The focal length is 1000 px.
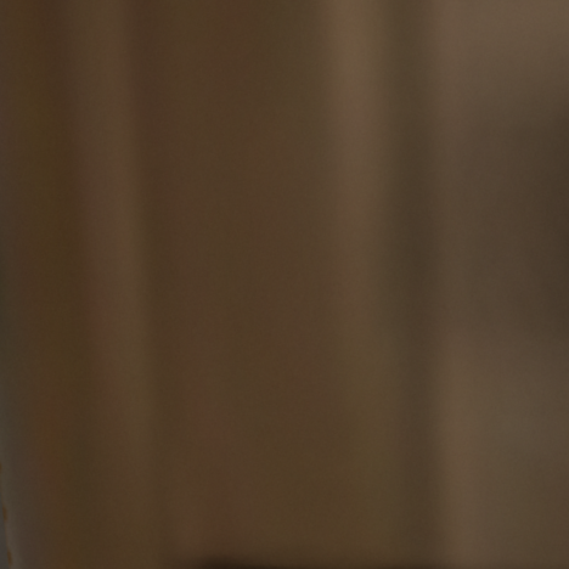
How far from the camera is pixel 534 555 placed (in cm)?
12.1

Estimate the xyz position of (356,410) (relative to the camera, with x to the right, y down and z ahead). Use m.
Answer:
(0.009, 0.016, 0.130)

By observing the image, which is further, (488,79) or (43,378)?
(43,378)

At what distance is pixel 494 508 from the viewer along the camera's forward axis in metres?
0.123

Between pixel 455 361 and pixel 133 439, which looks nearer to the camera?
pixel 455 361

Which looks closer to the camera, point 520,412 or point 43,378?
point 520,412

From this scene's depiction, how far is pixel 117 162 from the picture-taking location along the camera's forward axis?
0.466ft

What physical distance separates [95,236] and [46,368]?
0.022 meters

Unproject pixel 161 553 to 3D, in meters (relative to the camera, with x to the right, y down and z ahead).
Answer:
(-0.018, 0.040, 0.144)

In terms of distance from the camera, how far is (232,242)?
0.135m

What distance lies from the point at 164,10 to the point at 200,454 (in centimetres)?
6.1

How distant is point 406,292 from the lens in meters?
0.126

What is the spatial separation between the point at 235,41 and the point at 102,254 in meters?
0.036

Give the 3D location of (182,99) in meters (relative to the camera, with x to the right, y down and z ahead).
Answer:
(-0.014, -0.025, 0.137)

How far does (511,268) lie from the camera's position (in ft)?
0.395

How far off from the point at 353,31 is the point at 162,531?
0.074m

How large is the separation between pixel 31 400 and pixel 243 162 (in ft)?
0.169

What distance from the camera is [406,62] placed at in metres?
0.124

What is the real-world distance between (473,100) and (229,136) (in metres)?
0.033

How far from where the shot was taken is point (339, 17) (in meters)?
0.127

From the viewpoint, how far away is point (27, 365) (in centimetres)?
15.2
